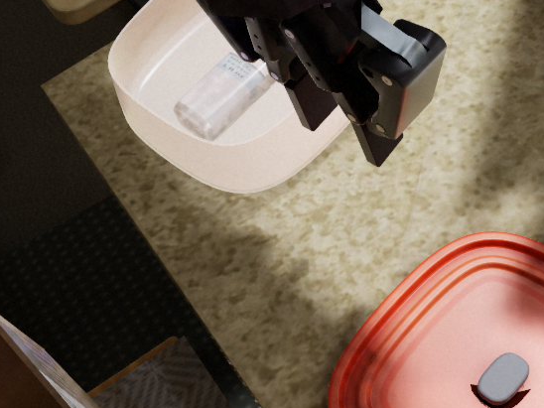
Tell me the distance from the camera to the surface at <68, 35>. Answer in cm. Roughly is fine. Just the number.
196

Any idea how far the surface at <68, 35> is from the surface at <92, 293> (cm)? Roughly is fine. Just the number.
61

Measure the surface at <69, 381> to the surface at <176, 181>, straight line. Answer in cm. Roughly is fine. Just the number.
15

